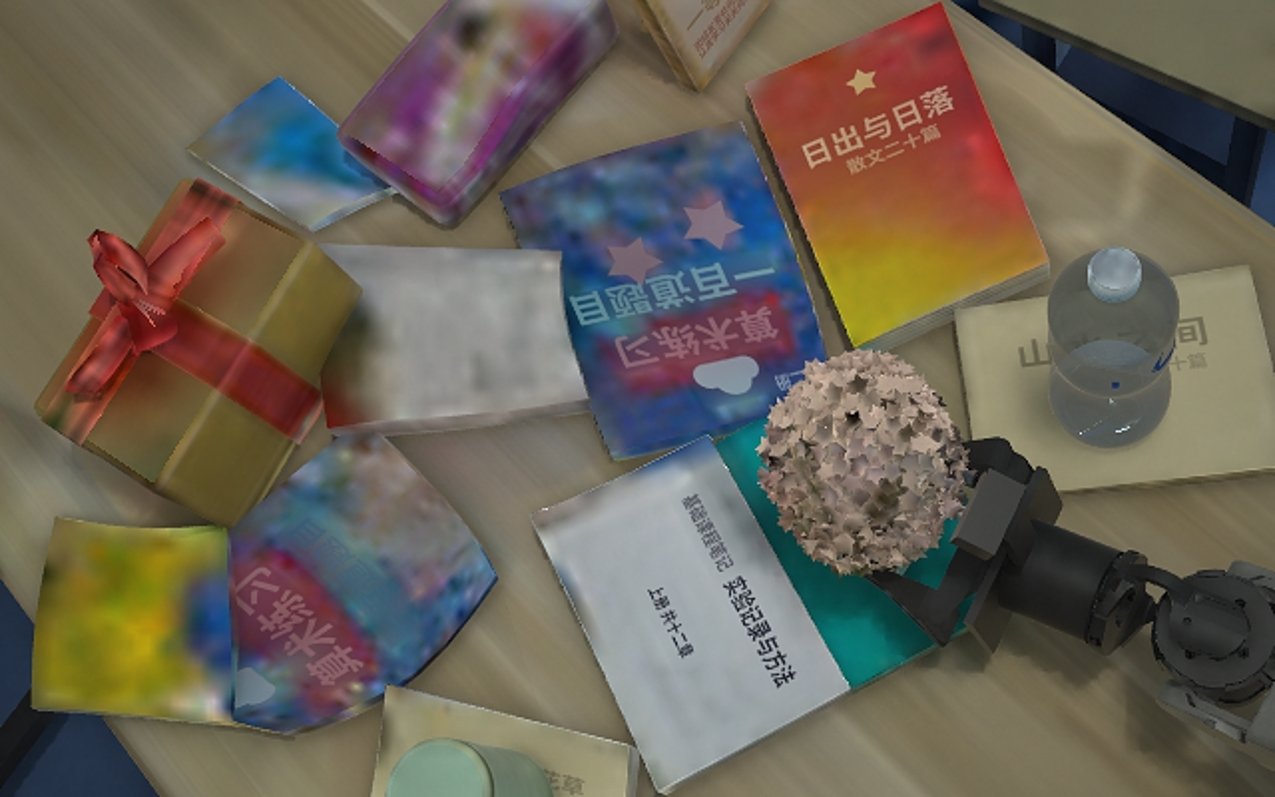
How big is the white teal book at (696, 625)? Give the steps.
True size ~ 20.5 cm
Endpoints: (622, 476), (757, 746)
Size in pixels = sqrt((757 - 622)**2 + (746 - 476)**2) = 302 px
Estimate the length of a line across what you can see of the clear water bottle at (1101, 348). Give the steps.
True size ~ 6.8 cm
Endpoints: (1050, 348), (1174, 348)
Size in pixels = 1174 - 1050 = 124 px
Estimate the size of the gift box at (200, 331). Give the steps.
True size ~ 20.3 cm
Endpoints: (122, 471), (264, 217)
Size in pixels = sqrt((264 - 122)**2 + (471 - 217)**2) = 291 px
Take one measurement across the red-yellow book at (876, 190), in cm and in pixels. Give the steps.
True size ~ 14.8 cm
Endpoints: (801, 222), (999, 139)
Size in pixels = sqrt((999 - 801)**2 + (222 - 139)**2) = 215 px
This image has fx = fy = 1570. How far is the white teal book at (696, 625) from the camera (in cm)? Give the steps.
Distance from the camera = focal length * true size / size in pixels = 1570 * 20.5 / 302 = 106.6 cm
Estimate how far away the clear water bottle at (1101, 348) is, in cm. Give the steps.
Distance from the camera = focal length * true size / size in pixels = 1570 * 6.8 / 124 = 86.1 cm
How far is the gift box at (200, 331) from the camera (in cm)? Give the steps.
Distance from the camera = focal length * true size / size in pixels = 1570 * 20.3 / 291 = 109.5 cm
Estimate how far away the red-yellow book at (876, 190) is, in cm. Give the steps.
Distance from the camera = focal length * true size / size in pixels = 1570 * 14.8 / 215 = 108.1 cm
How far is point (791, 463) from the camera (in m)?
0.89
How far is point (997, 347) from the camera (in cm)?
105.1
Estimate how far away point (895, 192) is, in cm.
109.4
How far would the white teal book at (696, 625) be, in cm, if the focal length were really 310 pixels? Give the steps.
Distance from the camera = focal length * true size / size in pixels = 310 * 20.5 / 302 = 21.0 cm
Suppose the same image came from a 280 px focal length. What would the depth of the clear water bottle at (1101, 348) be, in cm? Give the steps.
Distance from the camera = focal length * true size / size in pixels = 280 * 6.8 / 124 = 15.4 cm
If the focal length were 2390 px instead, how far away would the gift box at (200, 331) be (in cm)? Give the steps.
Distance from the camera = focal length * true size / size in pixels = 2390 * 20.3 / 291 = 166.7 cm
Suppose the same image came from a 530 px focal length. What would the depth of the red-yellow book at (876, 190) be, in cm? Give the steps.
Distance from the camera = focal length * true size / size in pixels = 530 * 14.8 / 215 = 36.5 cm
